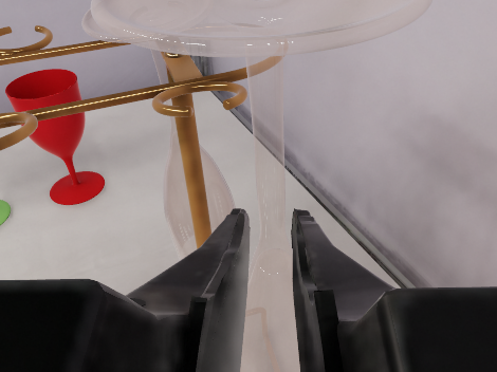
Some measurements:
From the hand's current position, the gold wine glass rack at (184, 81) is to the left.
